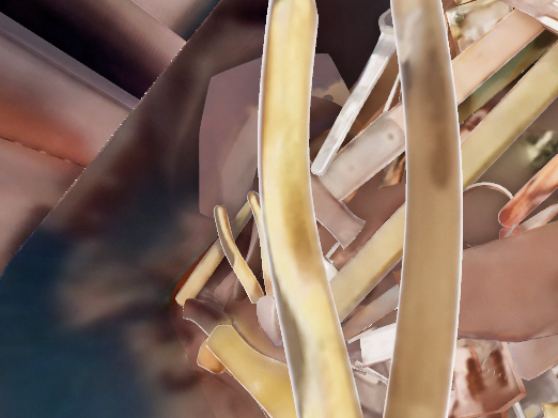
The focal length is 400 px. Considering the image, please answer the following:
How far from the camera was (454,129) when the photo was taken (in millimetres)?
86

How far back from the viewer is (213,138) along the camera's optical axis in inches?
13.36

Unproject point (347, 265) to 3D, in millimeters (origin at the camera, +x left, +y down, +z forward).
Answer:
(-57, 44, 305)

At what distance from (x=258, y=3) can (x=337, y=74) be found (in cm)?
9.0

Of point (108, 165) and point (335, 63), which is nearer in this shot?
point (108, 165)

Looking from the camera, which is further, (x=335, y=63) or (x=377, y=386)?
(x=335, y=63)

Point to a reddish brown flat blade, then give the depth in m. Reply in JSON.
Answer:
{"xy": [533, 263], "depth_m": 0.213}

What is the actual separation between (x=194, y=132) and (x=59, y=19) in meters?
0.139

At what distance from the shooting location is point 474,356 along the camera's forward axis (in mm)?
235

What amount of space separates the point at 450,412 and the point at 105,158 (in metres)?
0.291

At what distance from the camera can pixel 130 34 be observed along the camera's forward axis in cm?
39.2

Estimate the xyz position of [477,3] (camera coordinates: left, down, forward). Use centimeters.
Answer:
(-16.0, -16.4, 29.4)

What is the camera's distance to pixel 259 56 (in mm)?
318

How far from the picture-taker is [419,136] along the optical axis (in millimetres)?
87

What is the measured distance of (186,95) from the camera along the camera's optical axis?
1.031 feet

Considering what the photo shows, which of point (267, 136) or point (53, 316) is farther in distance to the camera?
point (53, 316)

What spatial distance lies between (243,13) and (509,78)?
20.1 centimetres

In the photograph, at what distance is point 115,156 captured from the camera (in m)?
0.322
